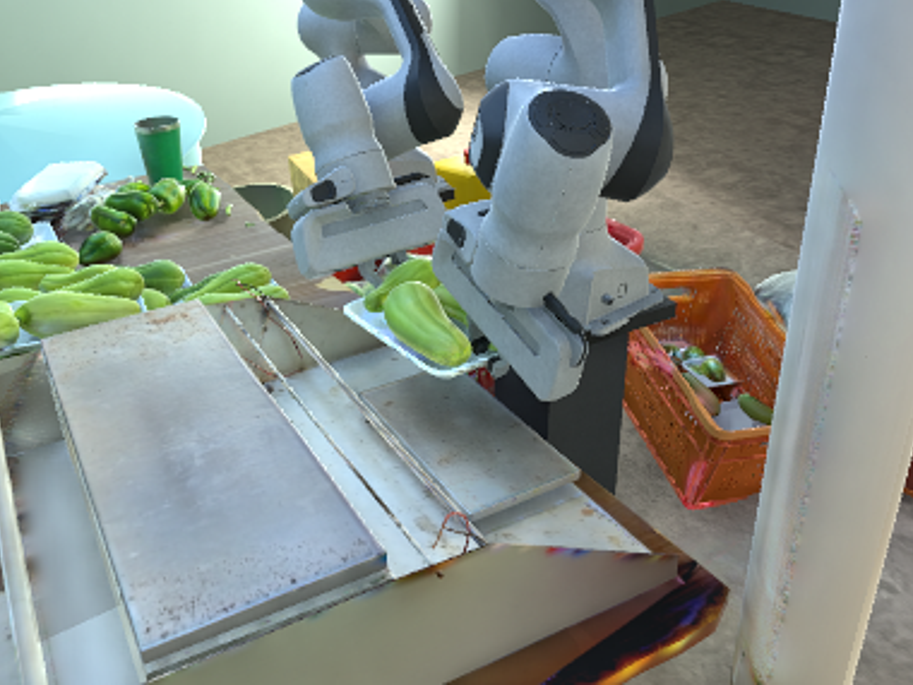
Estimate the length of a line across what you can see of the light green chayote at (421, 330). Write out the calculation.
Physical span ≈ 5.1 cm
Edges: (404, 343), (444, 314)
Span in the image = √((444 − 404)² + (343 − 314)²) = 49 px
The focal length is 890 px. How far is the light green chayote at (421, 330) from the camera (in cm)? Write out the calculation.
Depth = focal length × physical span / span in the image = 890 × 5.1 / 49 = 92.6 cm
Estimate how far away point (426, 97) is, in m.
1.069
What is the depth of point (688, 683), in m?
1.765
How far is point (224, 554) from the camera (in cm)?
68.4
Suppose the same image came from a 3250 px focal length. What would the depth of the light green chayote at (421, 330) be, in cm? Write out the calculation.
Depth = focal length × physical span / span in the image = 3250 × 5.1 / 49 = 338.3 cm
